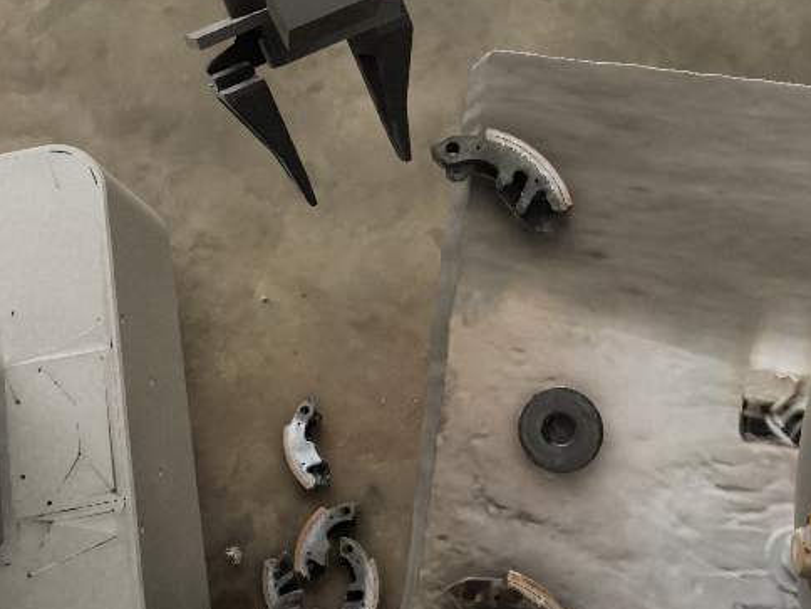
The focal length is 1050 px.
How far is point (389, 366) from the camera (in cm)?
108.3
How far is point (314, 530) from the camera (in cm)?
102.3
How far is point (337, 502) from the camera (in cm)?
104.9
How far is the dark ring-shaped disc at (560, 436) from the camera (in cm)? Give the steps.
Physical span ~ 4.6 cm
Opposite edges: (560, 385), (560, 472)
Span in the image = 472 - 385 = 87 px
Distance = focal length * physical span / span in the image = 1050 * 4.6 / 87 = 55.5 cm
